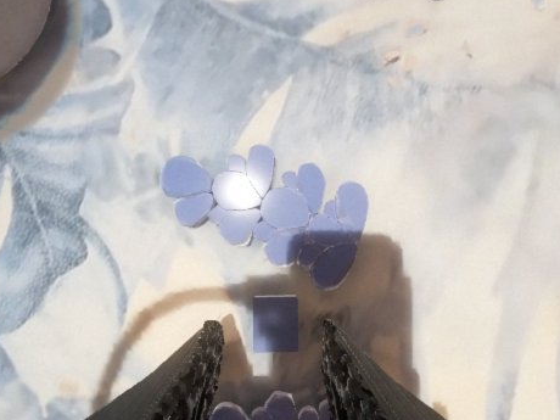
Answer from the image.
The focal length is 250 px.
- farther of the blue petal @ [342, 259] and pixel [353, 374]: The blue petal @ [342, 259].
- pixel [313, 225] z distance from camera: 0.10 m.
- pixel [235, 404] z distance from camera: 0.10 m.
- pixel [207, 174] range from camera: 0.10 m.
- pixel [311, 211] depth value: 0.10 m.
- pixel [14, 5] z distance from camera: 0.10 m.
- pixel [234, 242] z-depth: 0.10 m.
